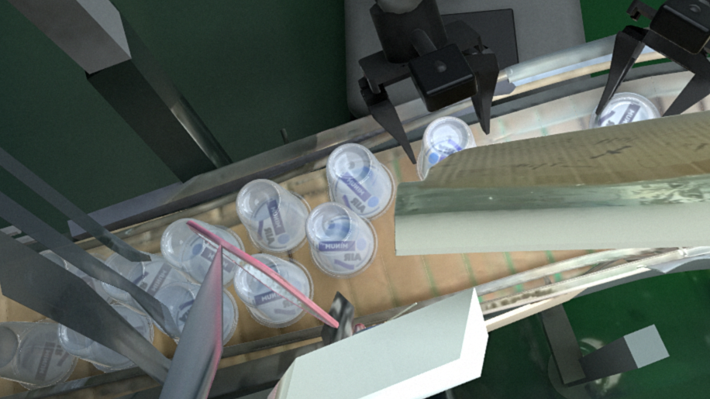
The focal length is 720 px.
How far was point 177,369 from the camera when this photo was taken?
1.387 ft

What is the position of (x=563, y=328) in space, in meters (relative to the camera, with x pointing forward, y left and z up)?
(1.111, -0.324, -0.200)

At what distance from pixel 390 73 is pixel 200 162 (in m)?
0.233

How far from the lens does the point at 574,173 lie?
44.1 centimetres

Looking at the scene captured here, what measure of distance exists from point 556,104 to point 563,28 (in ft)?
2.312

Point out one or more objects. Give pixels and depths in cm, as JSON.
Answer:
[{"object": "clear cup", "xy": [339, 254], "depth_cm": 65.1}, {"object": "water cup", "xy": [279, 231], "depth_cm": 67.7}]

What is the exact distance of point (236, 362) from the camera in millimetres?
699

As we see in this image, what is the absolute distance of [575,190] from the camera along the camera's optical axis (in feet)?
1.330

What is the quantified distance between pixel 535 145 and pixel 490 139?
176 mm

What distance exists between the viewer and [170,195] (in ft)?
2.424

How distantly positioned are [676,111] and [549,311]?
579mm

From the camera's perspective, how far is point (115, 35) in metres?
0.558

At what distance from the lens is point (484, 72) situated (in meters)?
0.611

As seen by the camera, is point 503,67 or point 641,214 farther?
point 503,67

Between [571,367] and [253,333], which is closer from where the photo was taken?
[253,333]

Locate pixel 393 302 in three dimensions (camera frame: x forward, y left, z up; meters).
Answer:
(0.692, -0.037, -0.098)

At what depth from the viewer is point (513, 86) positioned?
708mm

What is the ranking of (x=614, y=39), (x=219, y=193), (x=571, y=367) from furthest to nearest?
(x=571, y=367) > (x=219, y=193) > (x=614, y=39)
